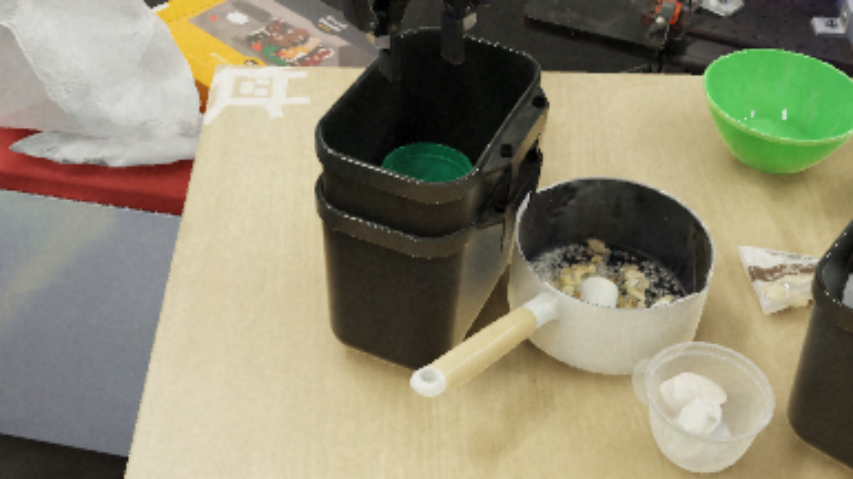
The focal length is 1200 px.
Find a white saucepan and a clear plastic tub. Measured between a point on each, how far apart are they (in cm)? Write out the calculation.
White saucepan: at (623, 333), depth ≈ 93.9 cm
Clear plastic tub: at (743, 395), depth ≈ 91.5 cm
Gap in the image plane ≈ 9.6 cm
Depth gap = 93.9 - 91.5 = 2.4 cm
Straight-line distance = sqrt(gap in the image plane^2 + depth gap^2) = sqrt(9.6^2 + 2.4^2) = 9.9 cm
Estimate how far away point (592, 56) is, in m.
2.705
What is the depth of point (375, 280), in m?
0.909
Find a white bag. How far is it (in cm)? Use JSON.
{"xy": [34, 14], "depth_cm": 134.2}
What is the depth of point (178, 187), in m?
1.446
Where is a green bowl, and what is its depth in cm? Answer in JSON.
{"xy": [780, 105], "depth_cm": 125.7}
